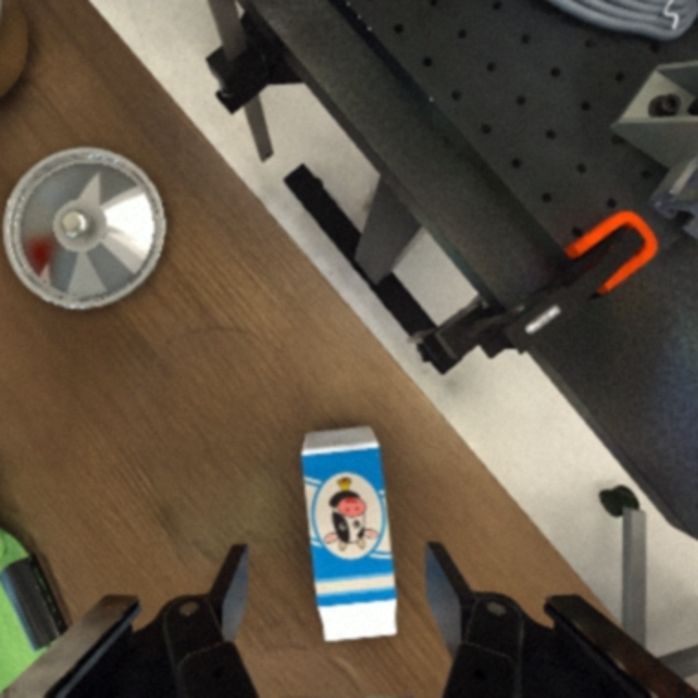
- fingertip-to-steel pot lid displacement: 146 millimeters left; 168 millimeters up; 64 millimeters forward
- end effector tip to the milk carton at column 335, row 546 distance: 37 millimeters
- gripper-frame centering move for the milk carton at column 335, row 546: 1 millimeter right; 12 millimeters down
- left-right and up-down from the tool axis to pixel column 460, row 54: 72 millimeters right; 250 millimeters up
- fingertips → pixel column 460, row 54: 265 millimeters
